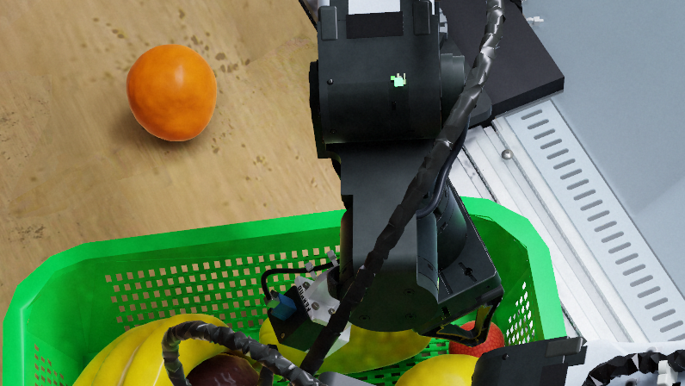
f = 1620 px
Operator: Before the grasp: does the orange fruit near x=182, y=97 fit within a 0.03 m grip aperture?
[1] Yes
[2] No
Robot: [2] No
